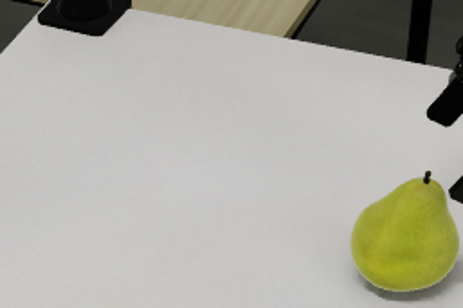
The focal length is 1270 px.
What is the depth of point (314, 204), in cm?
103.5
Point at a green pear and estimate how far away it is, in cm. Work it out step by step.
Pixel: (409, 244)
Endpoints: (355, 265), (451, 217)
Apparent size = sqrt((451 - 355)^2 + (265 - 217)^2) = 107 px
Real size ≈ 7.8 cm
Depth = focal length * real size / apparent size = 1270 * 7.8 / 107 = 92.6 cm
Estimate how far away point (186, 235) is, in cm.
101.9
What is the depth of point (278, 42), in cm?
121.5
